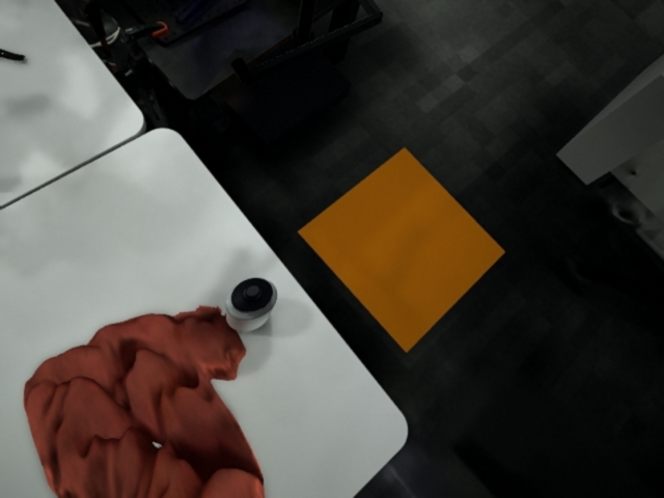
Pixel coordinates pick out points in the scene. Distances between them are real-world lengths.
- need distance point (98, 163) to point (216, 192)
Tell me briefly.
- It's about 267 millimeters.
- Could you estimate how far point (344, 211) is from the camera? Tell me briefly.
- It's 1894 millimeters away.
- Camera-to-point (4, 369) range? Tell me briefly.
- About 852 millimeters from the camera.
